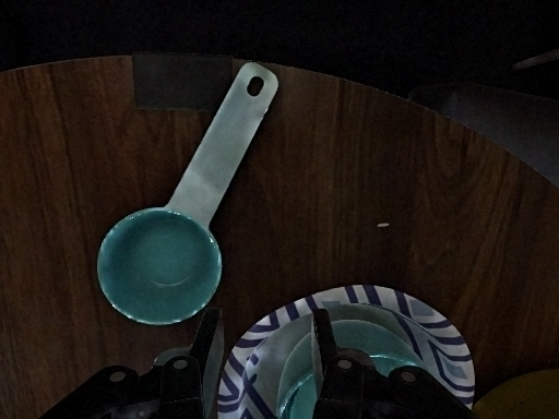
The nearer to the camera, of the surface at [513, 82] and the teal utensil at [171, 238], is the teal utensil at [171, 238].
Looking through the camera, the surface at [324, 4] is about 118.7 centimetres away.
In the comparison between the surface at [215, 224] and the surface at [354, 40], the closer to the camera is the surface at [215, 224].
Between the surface at [454, 297] and the surface at [193, 90], the more distant from the lens is the surface at [454, 297].
The surface at [116, 330] is at a depth of 24.7 centimetres.
